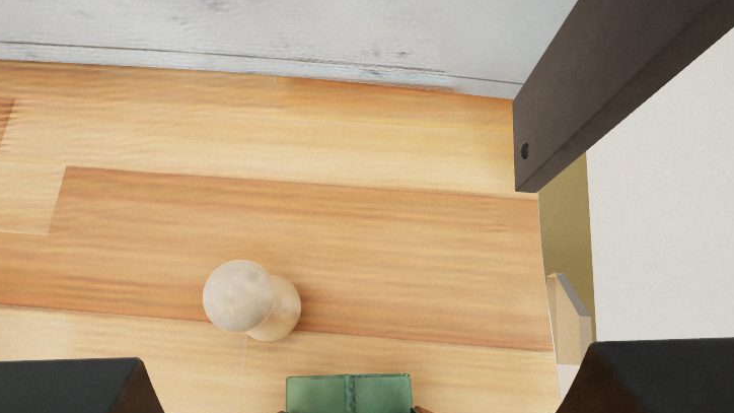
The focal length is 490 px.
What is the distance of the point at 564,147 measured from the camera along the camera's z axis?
0.16 m

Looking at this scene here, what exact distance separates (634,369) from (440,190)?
0.516 ft

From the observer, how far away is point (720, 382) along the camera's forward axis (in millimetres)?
47

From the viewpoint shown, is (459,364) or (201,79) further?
(201,79)

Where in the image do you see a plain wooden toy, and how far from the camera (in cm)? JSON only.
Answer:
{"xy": [258, 291], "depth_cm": 13.5}

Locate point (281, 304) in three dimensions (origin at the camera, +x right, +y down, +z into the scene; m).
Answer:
(-0.029, 0.033, 0.165)

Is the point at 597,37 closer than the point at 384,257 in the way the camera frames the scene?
Yes

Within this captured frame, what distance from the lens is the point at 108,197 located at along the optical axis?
0.20 meters

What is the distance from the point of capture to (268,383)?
7.22 inches

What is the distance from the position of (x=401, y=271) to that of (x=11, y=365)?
0.511 ft

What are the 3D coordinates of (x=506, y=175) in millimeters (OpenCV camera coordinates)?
(57, -13, 206)

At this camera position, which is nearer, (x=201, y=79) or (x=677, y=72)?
(x=677, y=72)

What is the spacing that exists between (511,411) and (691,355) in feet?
0.48

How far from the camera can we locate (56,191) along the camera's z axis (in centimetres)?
20.0

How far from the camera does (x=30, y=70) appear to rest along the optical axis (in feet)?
0.71

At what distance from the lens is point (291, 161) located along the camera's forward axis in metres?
0.21

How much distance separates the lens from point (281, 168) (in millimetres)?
205

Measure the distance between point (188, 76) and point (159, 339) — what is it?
11.3cm
